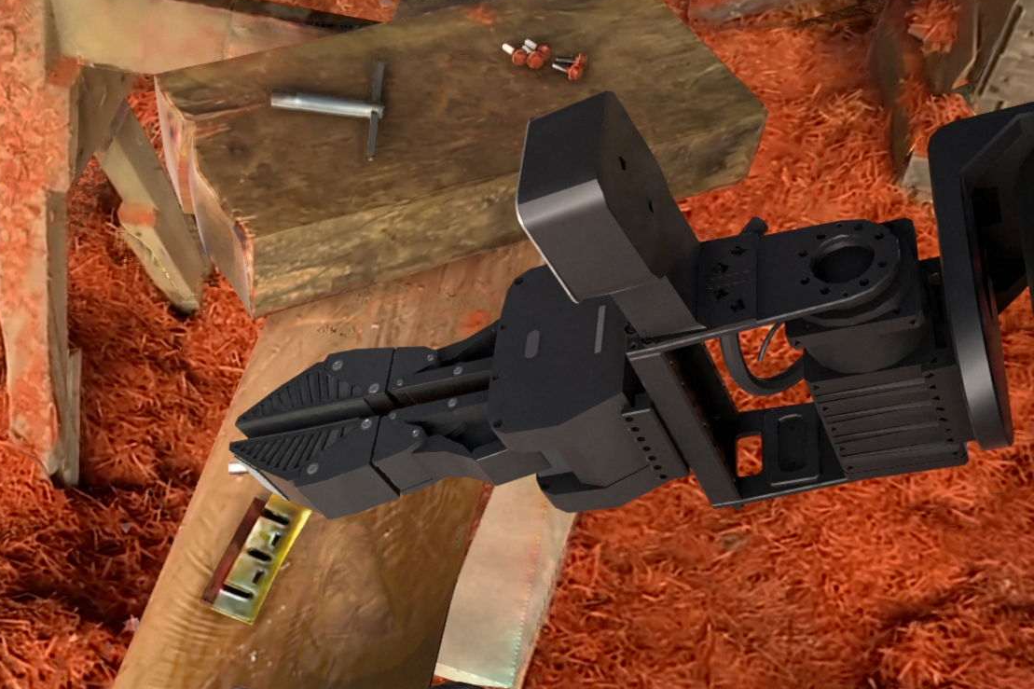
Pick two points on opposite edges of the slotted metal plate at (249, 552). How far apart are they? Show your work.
Real size ≈ 3.2 cm
Edge pixels: (229, 542), (278, 568)
Size in pixels = √((278 − 229)² + (568 − 542)²) = 55 px
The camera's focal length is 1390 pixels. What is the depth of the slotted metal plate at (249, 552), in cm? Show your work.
Distance = focal length × real size ÷ size in pixels = 1390 × 3.2 ÷ 55 = 80.9 cm
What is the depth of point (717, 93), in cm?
97.1
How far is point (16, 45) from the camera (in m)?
1.266
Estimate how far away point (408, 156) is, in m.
0.901
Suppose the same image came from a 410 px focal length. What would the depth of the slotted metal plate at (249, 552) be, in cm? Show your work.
Distance = focal length × real size ÷ size in pixels = 410 × 3.2 ÷ 55 = 23.9 cm
